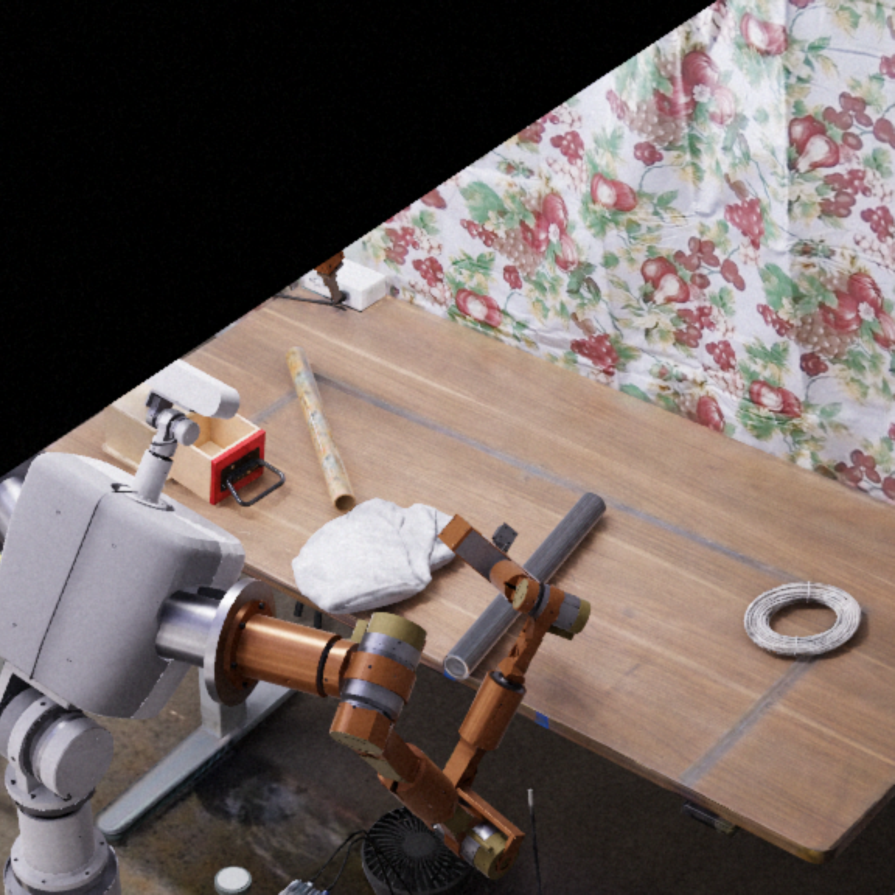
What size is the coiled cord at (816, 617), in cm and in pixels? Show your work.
Real size: about 17.2 cm
Edge pixels: (744, 624), (860, 613)
Size in the image = sqrt((860 - 744)^2 + (624 - 613)^2) = 117 px
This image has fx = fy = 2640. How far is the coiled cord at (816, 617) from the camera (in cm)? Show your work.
Depth = focal length * real size / size in the image = 2640 * 17.2 / 117 = 388.1 cm
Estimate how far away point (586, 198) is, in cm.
425.6
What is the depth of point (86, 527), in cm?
343.8
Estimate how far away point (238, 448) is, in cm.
415.9
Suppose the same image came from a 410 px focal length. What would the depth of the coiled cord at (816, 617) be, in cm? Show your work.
Depth = focal length * real size / size in the image = 410 * 17.2 / 117 = 60.3 cm
